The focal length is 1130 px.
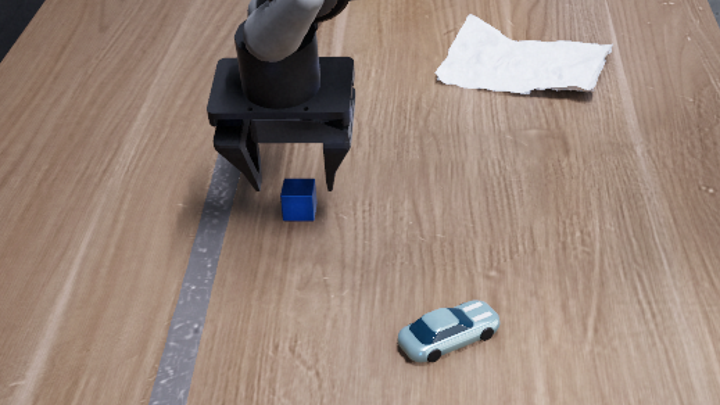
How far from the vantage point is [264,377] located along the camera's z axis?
75.2 cm

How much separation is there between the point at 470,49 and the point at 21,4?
0.534 m

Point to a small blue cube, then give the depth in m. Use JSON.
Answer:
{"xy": [300, 210], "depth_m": 0.890}

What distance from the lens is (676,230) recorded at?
0.866m

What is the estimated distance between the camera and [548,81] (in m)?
1.064

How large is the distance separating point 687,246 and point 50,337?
0.472 meters

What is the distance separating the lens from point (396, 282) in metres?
0.829

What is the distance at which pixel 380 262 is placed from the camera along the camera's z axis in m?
0.849

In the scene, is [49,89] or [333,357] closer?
[333,357]

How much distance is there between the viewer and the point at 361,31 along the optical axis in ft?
3.857

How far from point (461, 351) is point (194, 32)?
563 mm

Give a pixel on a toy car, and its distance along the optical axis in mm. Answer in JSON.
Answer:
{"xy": [434, 334], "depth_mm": 752}

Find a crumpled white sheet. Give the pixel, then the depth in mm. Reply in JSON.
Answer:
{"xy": [497, 65], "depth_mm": 1097}

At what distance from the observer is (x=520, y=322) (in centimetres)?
78.6

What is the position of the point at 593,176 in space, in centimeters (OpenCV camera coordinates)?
(19.4, -2.1, 93.3)

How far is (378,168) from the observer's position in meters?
0.957

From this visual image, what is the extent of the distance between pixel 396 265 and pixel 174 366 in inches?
7.25

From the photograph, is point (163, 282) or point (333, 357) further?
point (163, 282)

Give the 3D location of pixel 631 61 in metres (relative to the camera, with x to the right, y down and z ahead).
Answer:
(0.266, -0.138, 1.096)
